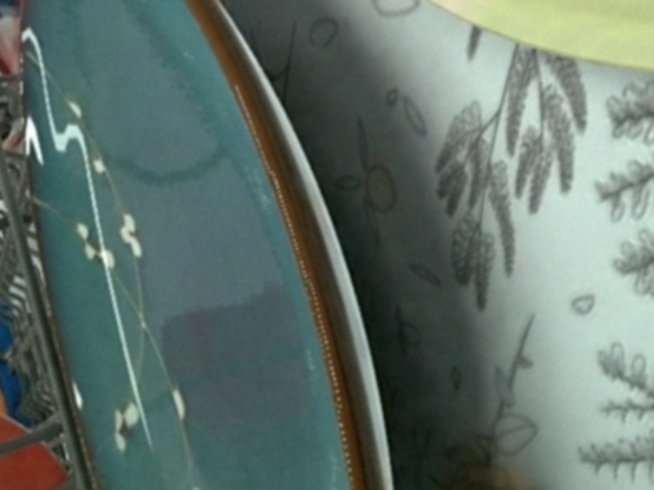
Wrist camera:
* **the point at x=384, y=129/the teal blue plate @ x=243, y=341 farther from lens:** the teal blue plate @ x=243, y=341
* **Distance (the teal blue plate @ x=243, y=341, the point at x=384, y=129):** 77 mm
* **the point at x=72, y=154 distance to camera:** 250 mm
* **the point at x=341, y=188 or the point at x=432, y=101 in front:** the point at x=432, y=101
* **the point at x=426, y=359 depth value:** 139 mm
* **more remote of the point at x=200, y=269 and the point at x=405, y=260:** the point at x=200, y=269
